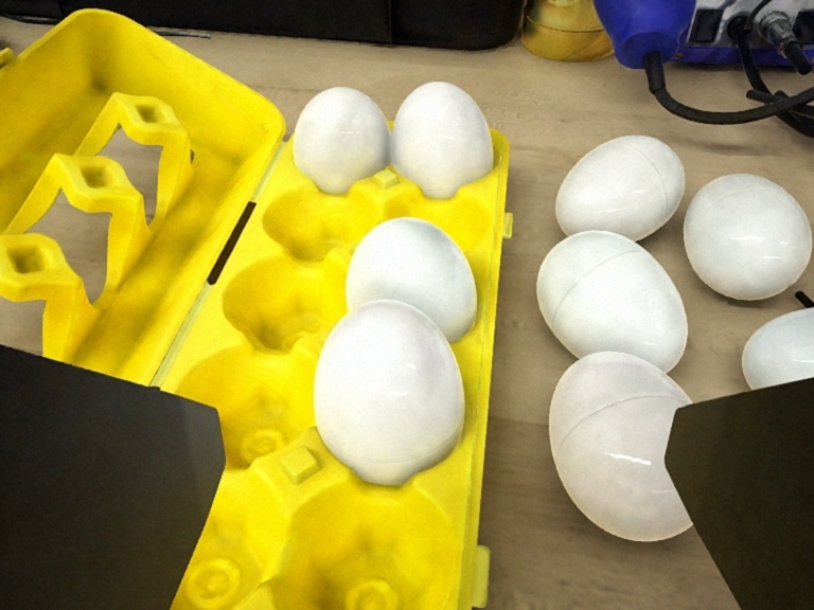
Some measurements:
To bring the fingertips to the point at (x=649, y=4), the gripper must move 11.5 cm right, 4.1 cm up and 28.4 cm forward.
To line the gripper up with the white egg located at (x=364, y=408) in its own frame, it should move 1.8 cm left and 3.9 cm down.
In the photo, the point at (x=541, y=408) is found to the right of the gripper.
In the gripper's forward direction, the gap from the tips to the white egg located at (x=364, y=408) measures 5.8 cm.
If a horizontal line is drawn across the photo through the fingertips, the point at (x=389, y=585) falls below it.
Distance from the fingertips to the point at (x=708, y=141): 32.7 cm.
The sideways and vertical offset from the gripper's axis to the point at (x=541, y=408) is 4.2 cm right and 7.7 cm down.
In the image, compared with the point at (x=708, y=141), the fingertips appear lower.
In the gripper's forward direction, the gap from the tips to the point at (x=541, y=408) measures 10.9 cm.
